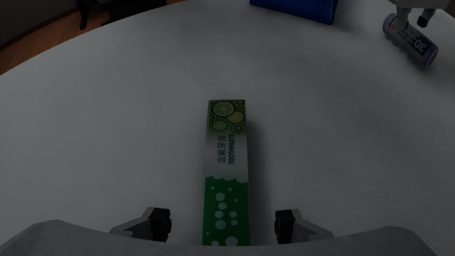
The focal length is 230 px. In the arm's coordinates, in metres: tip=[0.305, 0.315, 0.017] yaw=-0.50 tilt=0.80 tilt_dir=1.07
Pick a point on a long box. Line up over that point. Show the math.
Long box: pixel (229, 160)
Spot straight below the gripper: (222, 219)
Error right in the image ~ 0.005 m
Error up in the image ~ 0.047 m
Image right, in the arm's axes = (cos(yaw), sin(yaw)) = (cos(-0.50), sin(-0.50)) = (0.878, -0.479)
Image up, in the arm's axes = (-sin(yaw), cos(yaw)) = (0.479, 0.878)
Move = error right * image right + error up * image up = 0.005 * (0.878, -0.479) + 0.047 * (0.479, 0.878) = (0.027, 0.039) m
Target = tip + move = (0.305, 0.315) + (0.027, 0.039) = (0.332, 0.354) m
Length of the move = sqrt(0.027**2 + 0.039**2) = 0.047 m
Lined up before the move (within 0.02 m)? 0.047 >= 0.02, so no
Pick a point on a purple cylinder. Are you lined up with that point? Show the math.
Purple cylinder: pixel (425, 57)
Spot straight below the gripper: (222, 219)
Error right in the image ~ 0.323 m
Error up in the image ~ 0.206 m
Image right, in the arm's axes = (cos(yaw), sin(yaw)) = (cos(-0.50), sin(-0.50)) = (0.878, -0.479)
Image up, in the arm's axes = (-sin(yaw), cos(yaw)) = (0.479, 0.878)
Move = error right * image right + error up * image up = 0.323 * (0.878, -0.479) + 0.206 * (0.479, 0.878) = (0.382, 0.026) m
Target = tip + move = (0.305, 0.315) + (0.382, 0.026) = (0.687, 0.341) m
Length of the move = sqrt(0.382**2 + 0.026**2) = 0.383 m
Lined up (within 0.02 m)? 0.383 >= 0.02, so no
